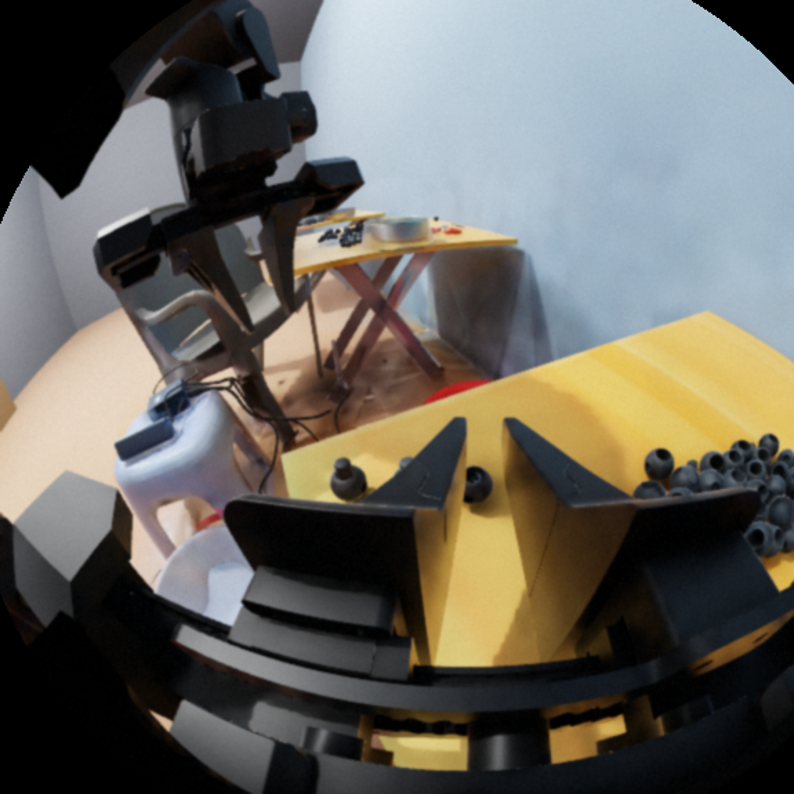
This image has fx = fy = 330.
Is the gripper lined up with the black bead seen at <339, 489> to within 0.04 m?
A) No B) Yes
A) No

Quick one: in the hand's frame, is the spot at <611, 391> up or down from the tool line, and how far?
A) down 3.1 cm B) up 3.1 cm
A) down 3.1 cm

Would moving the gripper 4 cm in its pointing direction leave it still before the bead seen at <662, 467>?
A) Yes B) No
B) No

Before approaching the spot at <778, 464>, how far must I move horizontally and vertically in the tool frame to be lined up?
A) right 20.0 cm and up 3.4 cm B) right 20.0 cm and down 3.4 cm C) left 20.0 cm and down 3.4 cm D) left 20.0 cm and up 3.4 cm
B) right 20.0 cm and down 3.4 cm

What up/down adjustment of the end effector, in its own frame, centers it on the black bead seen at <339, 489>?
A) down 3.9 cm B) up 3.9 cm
A) down 3.9 cm

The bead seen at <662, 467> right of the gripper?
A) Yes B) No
A) Yes

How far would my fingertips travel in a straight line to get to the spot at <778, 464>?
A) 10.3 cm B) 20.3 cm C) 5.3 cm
B) 20.3 cm

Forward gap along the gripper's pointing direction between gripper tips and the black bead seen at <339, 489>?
1.1 cm

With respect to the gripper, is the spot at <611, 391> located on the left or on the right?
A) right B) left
A) right

